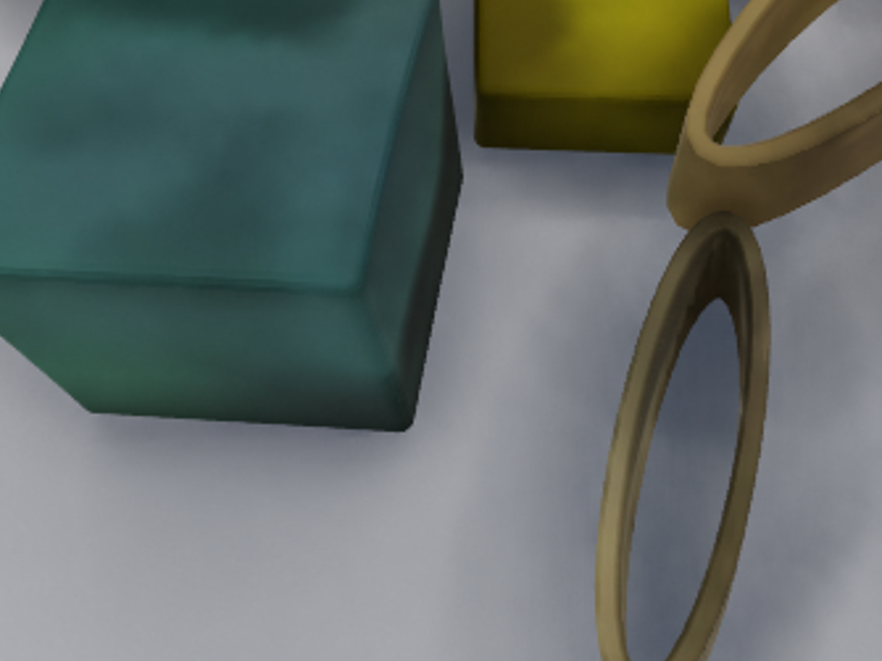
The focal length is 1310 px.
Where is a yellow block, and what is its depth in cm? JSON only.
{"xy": [564, 11], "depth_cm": 11.8}
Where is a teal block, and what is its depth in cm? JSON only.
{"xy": [204, 225], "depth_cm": 8.0}
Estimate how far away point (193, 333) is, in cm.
8.7
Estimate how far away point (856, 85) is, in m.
0.125
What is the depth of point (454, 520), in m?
0.104
